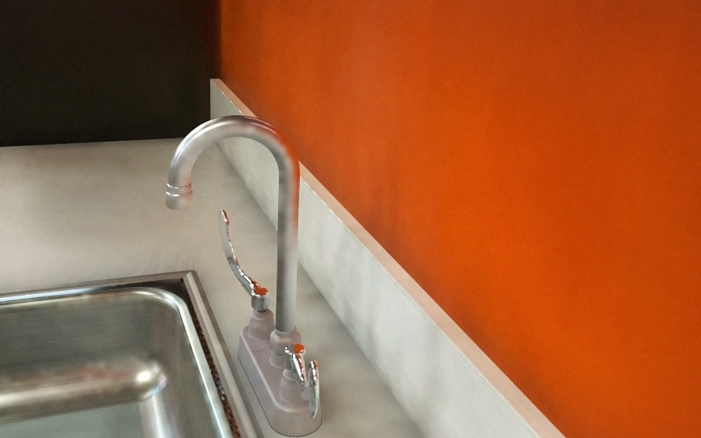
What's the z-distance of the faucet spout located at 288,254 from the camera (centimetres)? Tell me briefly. The faucet spout located at 288,254 sits about 61.1 cm away.
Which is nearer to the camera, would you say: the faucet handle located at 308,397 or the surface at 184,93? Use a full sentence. The faucet handle located at 308,397 is closer to the camera.
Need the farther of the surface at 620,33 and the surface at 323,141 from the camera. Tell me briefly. The more distant is the surface at 323,141.
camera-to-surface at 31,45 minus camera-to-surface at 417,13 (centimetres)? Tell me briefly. The gap is 59.4 cm.
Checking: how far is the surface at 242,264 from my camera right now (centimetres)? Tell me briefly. Approximately 88.1 cm.
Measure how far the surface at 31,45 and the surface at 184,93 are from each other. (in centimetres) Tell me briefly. I get 25.5 cm.
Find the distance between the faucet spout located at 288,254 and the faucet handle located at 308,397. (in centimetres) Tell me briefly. roughly 13.4 cm
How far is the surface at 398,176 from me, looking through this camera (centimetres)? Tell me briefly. The surface at 398,176 sits about 65.1 cm away.
